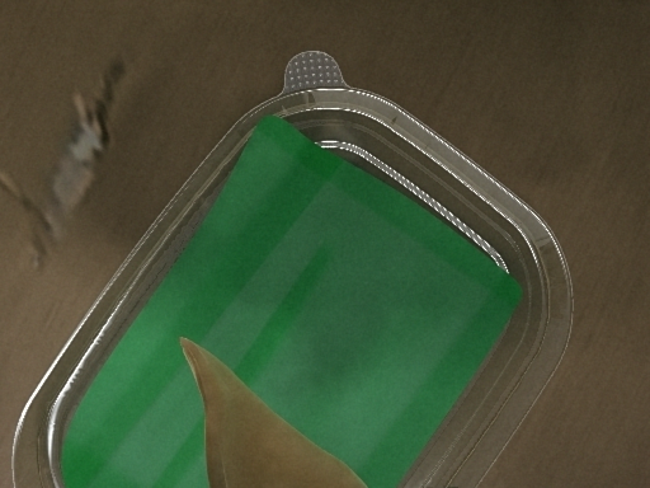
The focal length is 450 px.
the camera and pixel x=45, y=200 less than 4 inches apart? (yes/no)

no

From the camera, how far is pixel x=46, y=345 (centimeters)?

approximately 14.1 centimeters

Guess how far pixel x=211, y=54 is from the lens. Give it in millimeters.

approximately 141 millimeters

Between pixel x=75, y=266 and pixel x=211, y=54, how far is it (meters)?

approximately 0.080 meters

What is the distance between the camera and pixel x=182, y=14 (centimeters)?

approximately 14.0 centimeters

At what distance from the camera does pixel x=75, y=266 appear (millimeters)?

approximately 141 millimeters

